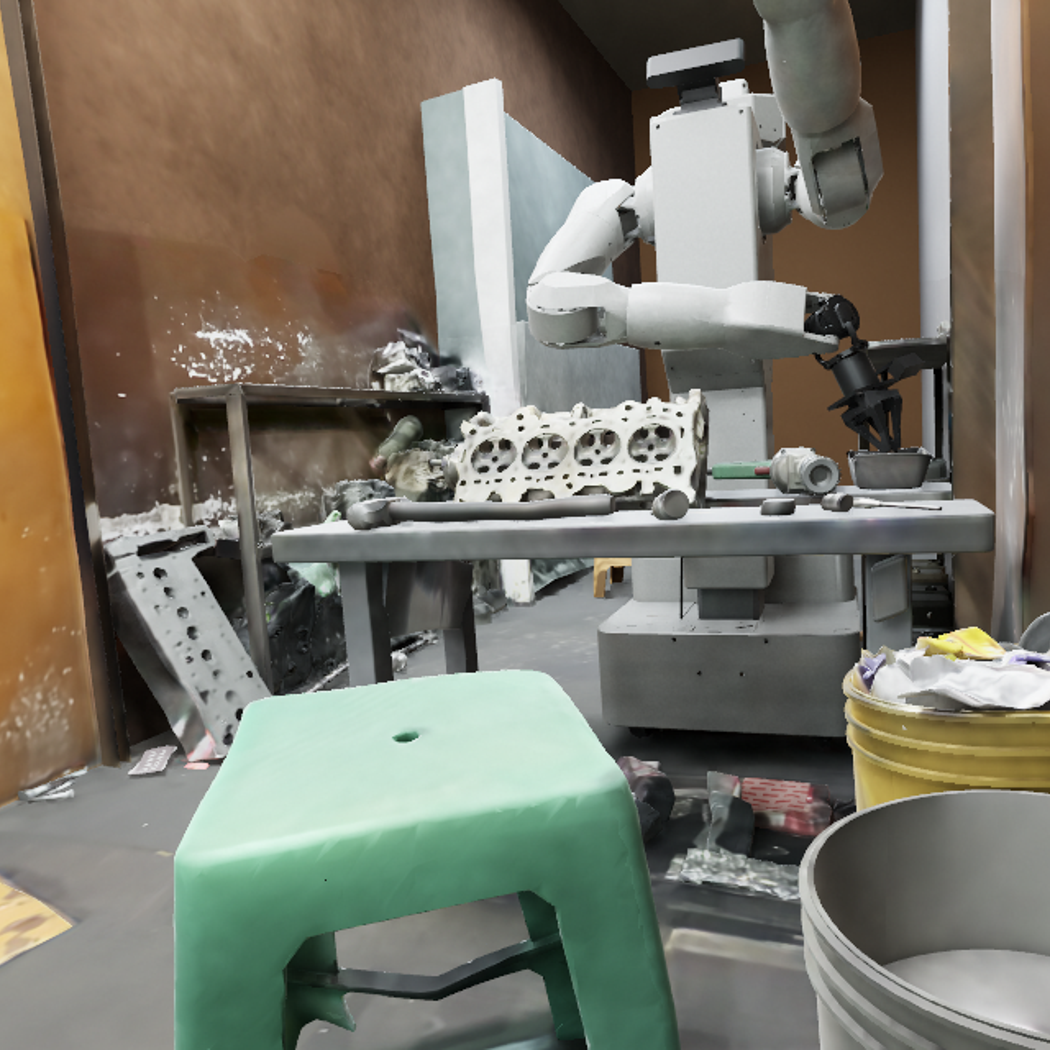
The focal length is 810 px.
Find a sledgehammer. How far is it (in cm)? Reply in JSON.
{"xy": [389, 509], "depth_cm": 110.7}
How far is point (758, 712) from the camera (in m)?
1.50
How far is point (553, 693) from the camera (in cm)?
70.6
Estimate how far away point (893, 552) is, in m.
0.87
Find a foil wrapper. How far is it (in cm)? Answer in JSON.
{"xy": [734, 871], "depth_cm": 109.5}
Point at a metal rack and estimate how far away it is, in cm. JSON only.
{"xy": [225, 548], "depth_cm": 189.1}
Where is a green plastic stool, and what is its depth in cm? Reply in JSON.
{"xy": [540, 798], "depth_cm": 50.8}
